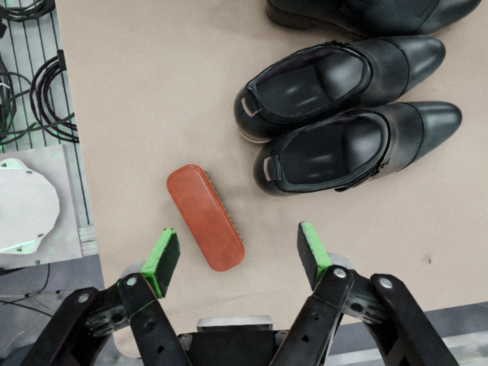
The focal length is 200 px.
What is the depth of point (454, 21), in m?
0.263
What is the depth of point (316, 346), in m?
0.067
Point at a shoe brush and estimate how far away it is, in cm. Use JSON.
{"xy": [218, 227], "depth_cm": 24.8}
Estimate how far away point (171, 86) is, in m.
0.285
